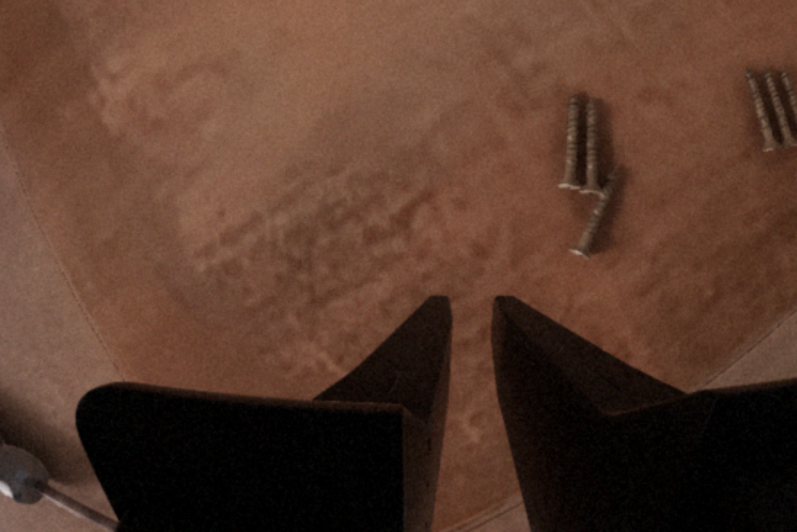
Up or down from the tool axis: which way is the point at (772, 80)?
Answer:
up
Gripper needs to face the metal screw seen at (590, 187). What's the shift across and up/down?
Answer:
right 3.9 cm; up 1.9 cm
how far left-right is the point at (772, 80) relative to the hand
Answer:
right 11.0 cm
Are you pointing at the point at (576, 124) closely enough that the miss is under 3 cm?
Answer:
no
